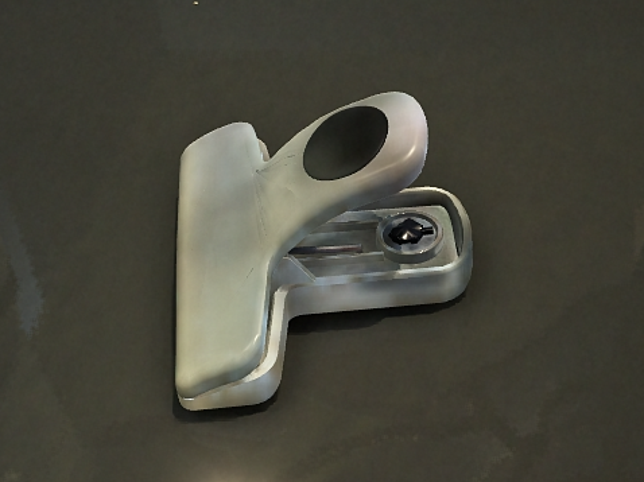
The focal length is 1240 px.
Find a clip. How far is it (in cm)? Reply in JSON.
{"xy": [294, 249], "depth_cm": 30.0}
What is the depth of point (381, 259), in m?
0.301
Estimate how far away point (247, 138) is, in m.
0.321
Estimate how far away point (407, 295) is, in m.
0.297
